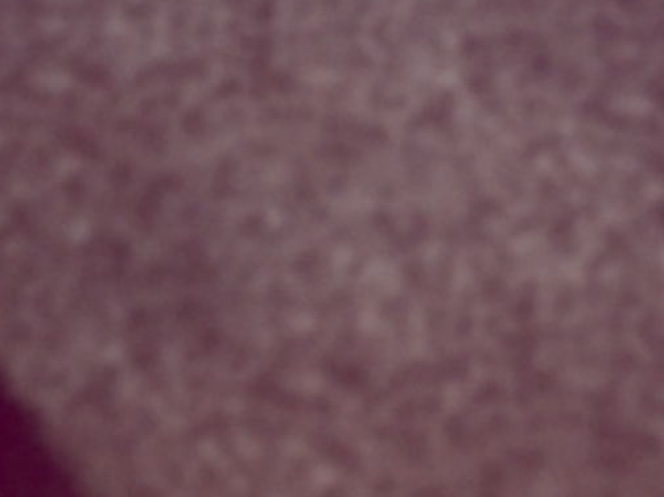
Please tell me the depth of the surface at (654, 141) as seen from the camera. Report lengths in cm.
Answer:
It's 44.8 cm away.
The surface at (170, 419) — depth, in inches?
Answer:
Somewhere near 16.5 in.
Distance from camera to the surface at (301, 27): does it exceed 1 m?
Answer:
nope
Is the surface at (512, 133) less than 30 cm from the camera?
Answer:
nope
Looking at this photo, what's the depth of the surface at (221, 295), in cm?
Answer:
Roughly 43.0 cm from the viewpoint.
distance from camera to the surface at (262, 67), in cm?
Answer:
Its depth is about 44.8 cm.
